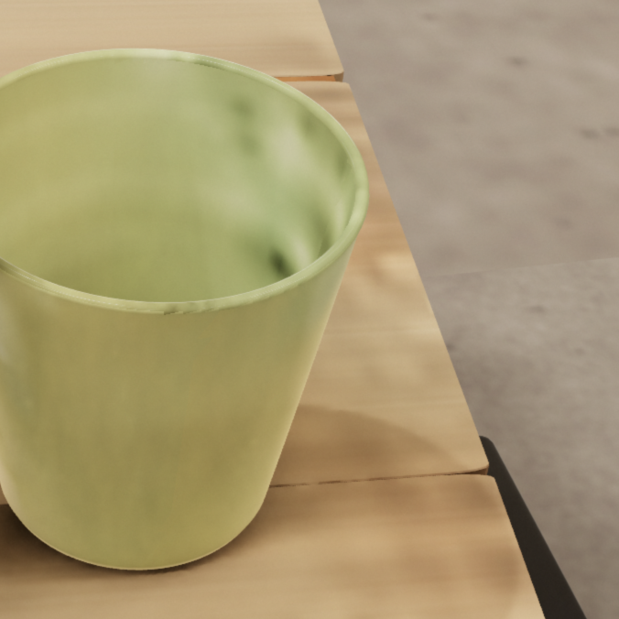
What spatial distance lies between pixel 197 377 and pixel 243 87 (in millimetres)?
69

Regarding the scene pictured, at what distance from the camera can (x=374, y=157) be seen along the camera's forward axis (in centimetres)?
49.4

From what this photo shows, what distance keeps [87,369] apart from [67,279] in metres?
0.068

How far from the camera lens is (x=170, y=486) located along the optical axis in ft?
1.176

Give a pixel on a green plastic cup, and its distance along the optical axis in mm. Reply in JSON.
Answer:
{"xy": [106, 235], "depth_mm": 397}

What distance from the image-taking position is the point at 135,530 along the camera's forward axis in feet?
1.207

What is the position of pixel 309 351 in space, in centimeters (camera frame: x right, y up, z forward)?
(0.0, -0.8, 35.4)

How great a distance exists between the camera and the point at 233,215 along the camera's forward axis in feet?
1.284

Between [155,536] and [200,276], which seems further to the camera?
[200,276]

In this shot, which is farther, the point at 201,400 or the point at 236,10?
the point at 236,10

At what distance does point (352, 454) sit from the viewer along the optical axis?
0.412 m

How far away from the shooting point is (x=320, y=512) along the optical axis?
0.398m

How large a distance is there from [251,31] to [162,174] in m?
0.150

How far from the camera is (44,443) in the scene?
0.355m

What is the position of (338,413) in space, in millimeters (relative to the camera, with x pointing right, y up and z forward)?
(6, -22, 421)

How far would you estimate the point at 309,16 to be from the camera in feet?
1.776

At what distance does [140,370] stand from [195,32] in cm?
21.5

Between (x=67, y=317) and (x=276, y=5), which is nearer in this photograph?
(x=67, y=317)
